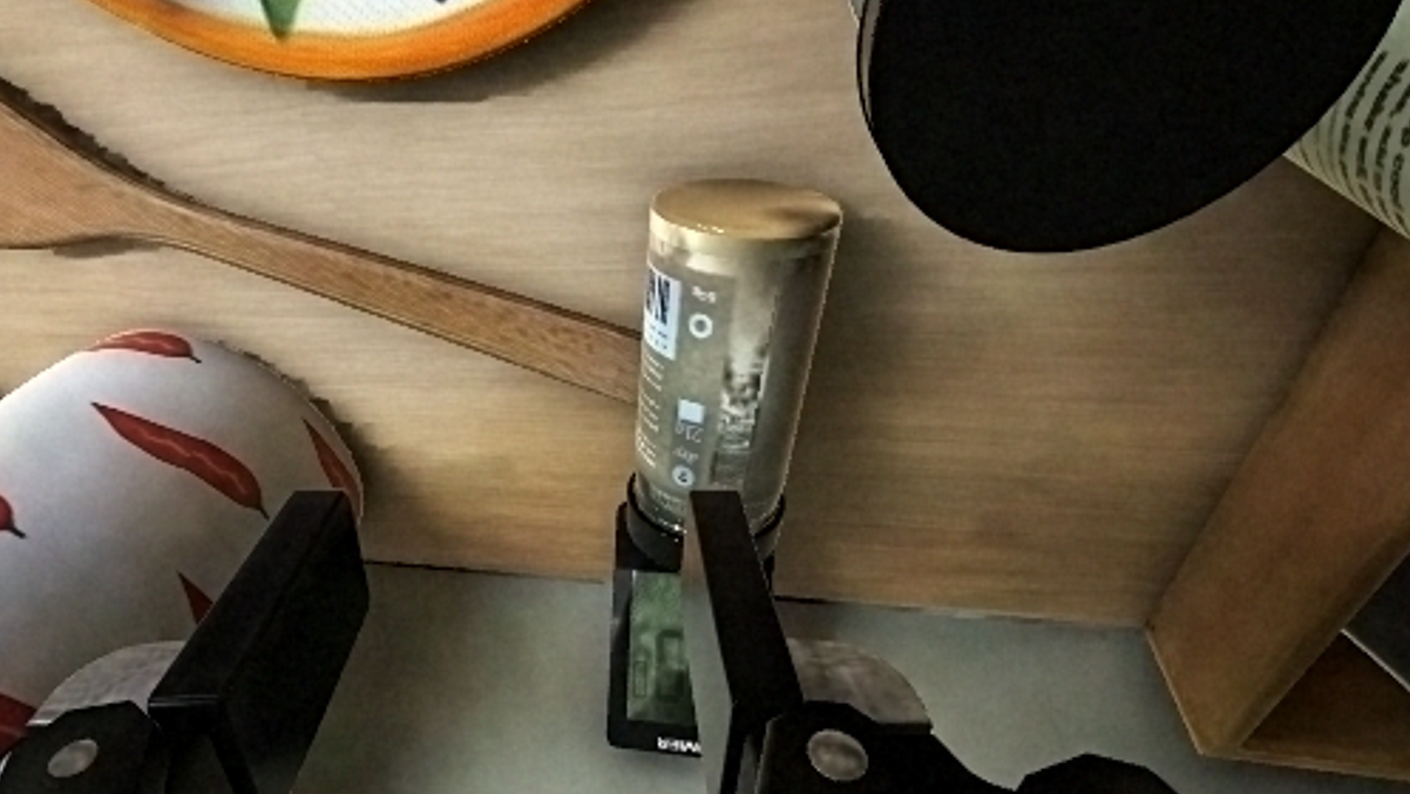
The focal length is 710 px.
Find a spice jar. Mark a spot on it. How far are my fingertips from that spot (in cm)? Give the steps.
Where the fingertips would meet: pixel (521, 535), depth ≈ 10.4 cm
Spice jar: pixel (713, 392), depth ≈ 18.2 cm
Forward = object depth - fingertip depth = 18.2 - 10.4 = 7.8 cm
Right of the fingertips ≈ 4.0 cm
Down from the fingertips ≈ -2.6 cm
Total distance = sqrt(forward^2 + right^2 + down^2) = sqrt(7.8^2 + 4.0^2 + (-2.6)^2) = 9.1 cm
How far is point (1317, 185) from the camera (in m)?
0.170
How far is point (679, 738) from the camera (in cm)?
25.0
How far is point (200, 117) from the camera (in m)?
0.218
